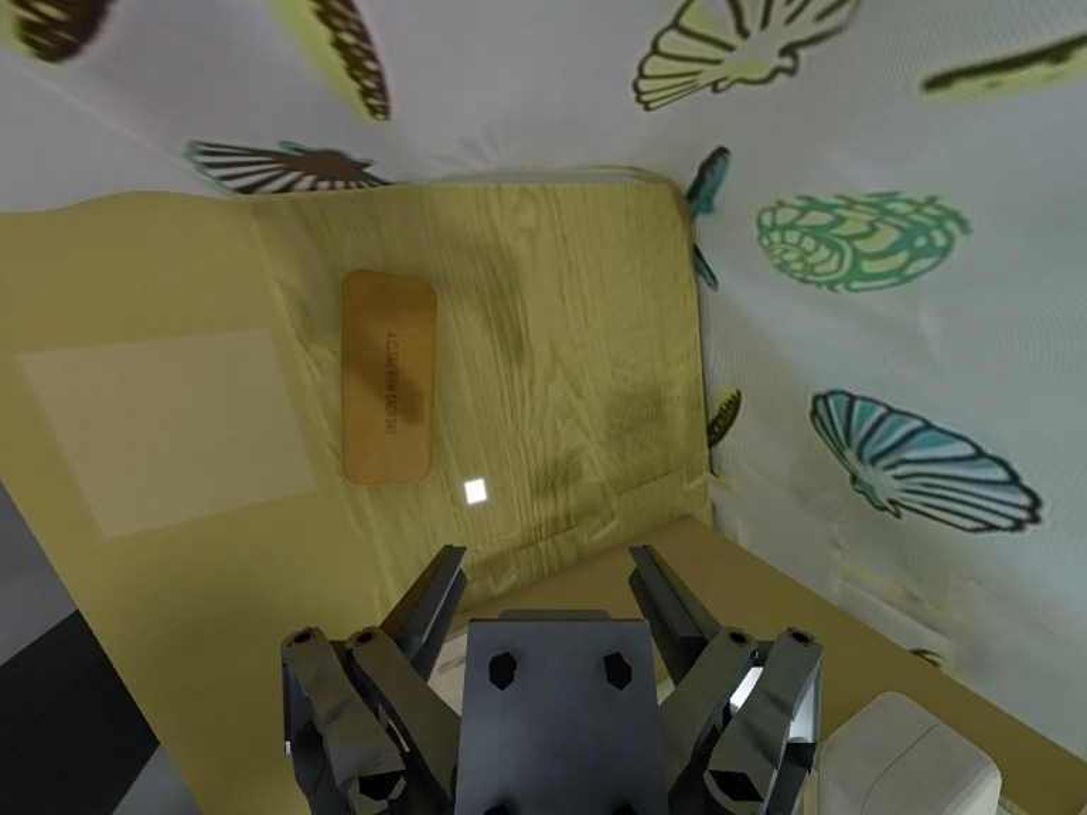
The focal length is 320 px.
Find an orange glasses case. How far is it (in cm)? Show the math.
Pixel: (378, 350)
Edges: (388, 271), (388, 485)
Size in pixels = 485 − 271 = 214 px
Actual size ≈ 16.1 cm
Depth = focal length × actual size / size in pixels = 320 × 16.1 / 214 = 24.1 cm
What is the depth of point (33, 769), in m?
0.316
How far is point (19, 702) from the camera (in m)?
0.356
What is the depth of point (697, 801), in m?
0.061
